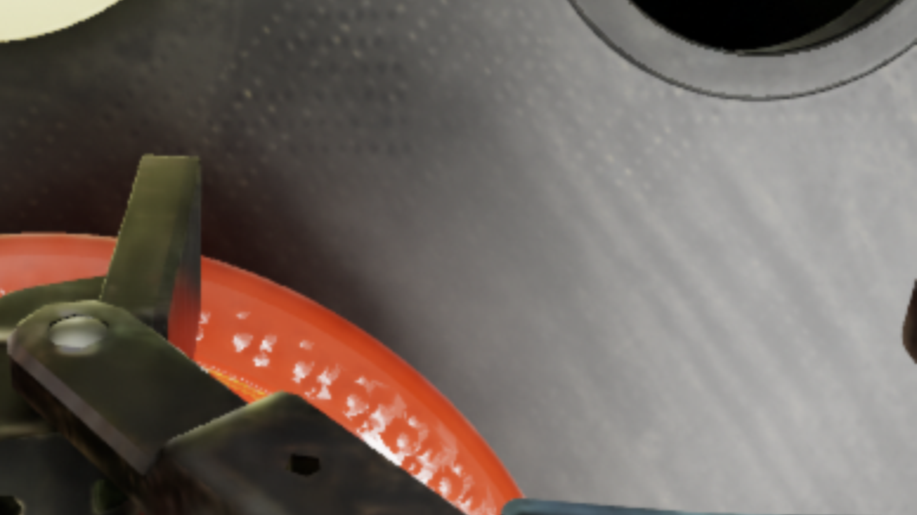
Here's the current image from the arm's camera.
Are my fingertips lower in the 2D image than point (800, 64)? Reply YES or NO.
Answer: YES.
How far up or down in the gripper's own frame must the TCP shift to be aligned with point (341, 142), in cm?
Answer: The up/down move of the end effector in its own frame that lines it up with point (341, 142) is 3 centimeters down.
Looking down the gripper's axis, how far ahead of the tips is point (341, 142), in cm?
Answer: Approx. 8 centimeters.
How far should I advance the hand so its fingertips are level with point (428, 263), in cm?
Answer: 7 centimeters or so.
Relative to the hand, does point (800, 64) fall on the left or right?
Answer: My answer: right.
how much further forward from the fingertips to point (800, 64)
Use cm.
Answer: It's 8 centimeters.
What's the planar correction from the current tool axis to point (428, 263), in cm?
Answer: Shift 1 centimeter to the left and 5 centimeters down.
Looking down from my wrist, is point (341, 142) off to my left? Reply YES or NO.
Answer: YES
